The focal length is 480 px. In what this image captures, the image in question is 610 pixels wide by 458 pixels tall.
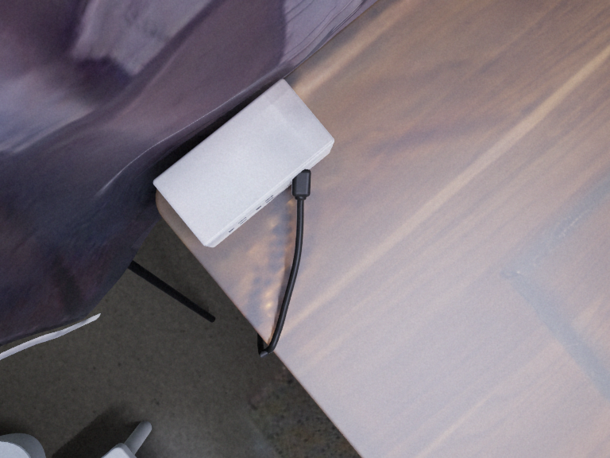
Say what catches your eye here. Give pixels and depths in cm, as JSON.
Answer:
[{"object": "white power outlet box", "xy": [237, 180], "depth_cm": 40.0}]

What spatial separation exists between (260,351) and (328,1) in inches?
11.75

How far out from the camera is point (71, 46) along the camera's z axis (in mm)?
179

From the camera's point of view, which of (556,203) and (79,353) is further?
(79,353)

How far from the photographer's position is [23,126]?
0.661 feet

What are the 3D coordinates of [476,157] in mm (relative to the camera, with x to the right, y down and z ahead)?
(163, -69, 463)

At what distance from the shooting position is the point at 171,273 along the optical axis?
1.292m

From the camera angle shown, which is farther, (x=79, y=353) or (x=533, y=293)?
(x=79, y=353)

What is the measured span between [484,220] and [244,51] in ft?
0.907

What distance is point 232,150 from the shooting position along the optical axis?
40.1cm

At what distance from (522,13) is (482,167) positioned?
0.157 m

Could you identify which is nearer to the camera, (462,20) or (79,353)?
(462,20)

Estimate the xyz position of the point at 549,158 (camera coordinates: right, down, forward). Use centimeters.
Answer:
(23.5, -6.8, 46.7)

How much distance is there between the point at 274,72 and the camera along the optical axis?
40.9 centimetres

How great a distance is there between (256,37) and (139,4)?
0.398 feet

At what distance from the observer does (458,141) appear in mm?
462

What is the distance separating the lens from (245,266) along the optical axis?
44.4cm

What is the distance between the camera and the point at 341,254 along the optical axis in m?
0.450
